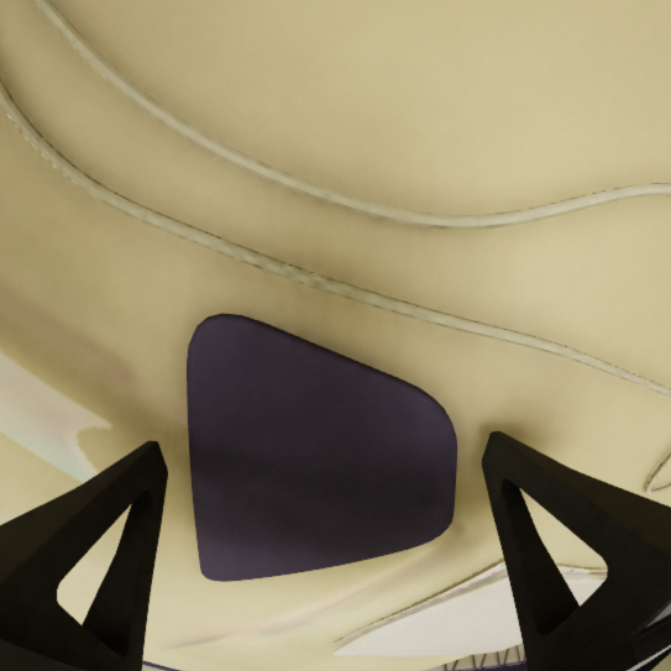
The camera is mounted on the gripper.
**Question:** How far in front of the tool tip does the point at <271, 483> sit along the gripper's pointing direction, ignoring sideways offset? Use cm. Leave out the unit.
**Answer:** 0.6

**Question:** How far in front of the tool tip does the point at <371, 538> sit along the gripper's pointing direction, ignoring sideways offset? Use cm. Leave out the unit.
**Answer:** 0.9

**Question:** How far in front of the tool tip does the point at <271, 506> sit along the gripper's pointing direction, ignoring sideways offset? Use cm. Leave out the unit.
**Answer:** 0.7

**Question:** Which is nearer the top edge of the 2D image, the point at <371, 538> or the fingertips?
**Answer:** the fingertips

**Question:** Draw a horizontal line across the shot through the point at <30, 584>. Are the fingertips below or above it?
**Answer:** above

